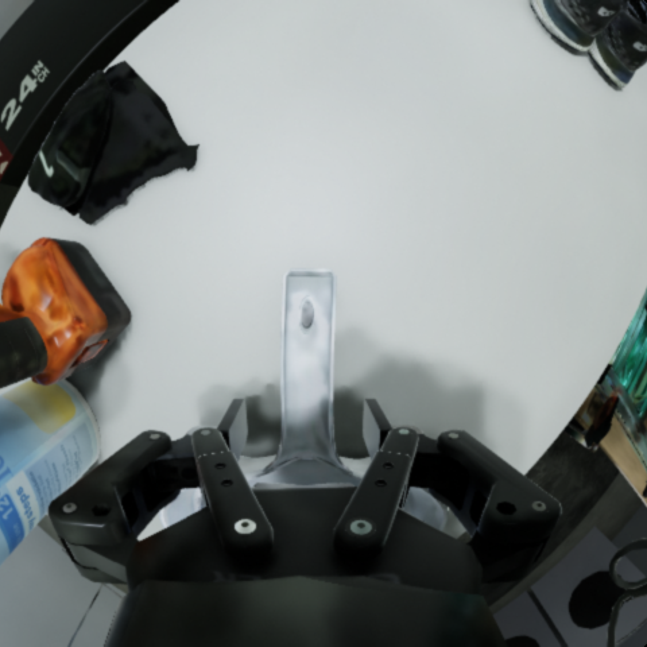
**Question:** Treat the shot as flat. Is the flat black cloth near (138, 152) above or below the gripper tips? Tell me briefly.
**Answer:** In the shot, the flat black cloth near (138, 152) is above the gripper tips.

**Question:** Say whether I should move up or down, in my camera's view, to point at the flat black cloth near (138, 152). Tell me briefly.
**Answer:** Nudge it up.

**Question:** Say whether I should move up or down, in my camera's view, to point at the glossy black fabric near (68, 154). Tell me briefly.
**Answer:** Nudge it up.

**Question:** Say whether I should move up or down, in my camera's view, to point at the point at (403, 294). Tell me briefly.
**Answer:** Nudge it up.

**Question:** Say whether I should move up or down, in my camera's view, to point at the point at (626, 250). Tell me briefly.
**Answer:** Nudge it up.

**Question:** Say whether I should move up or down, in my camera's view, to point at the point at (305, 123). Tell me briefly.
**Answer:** Nudge it up.

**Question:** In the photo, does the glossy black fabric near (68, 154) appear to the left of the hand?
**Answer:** Yes.

